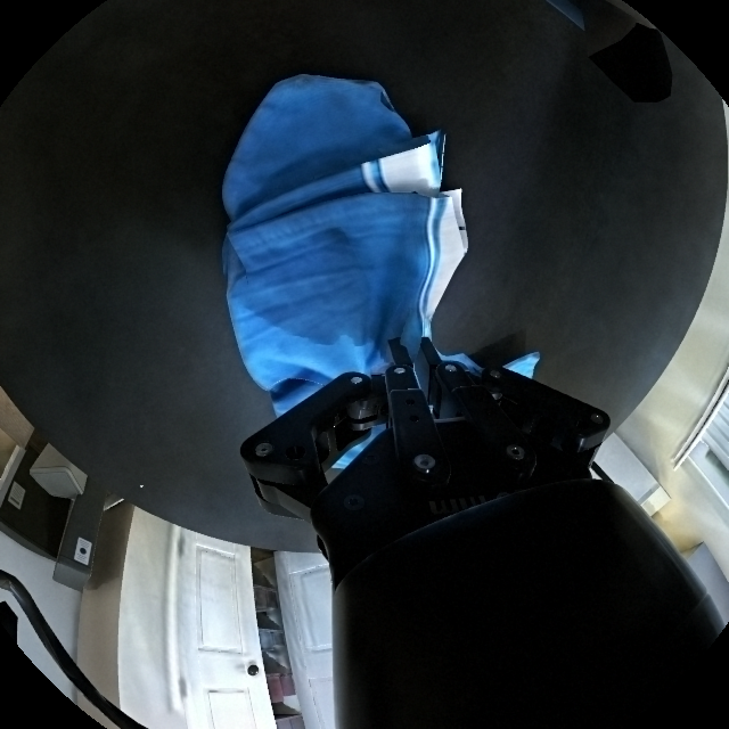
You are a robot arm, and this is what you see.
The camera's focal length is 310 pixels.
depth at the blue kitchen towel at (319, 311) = 15 cm
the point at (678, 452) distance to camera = 90 cm
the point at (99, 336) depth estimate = 15 cm
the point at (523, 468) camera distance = 7 cm
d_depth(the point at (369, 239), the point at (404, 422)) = 6 cm
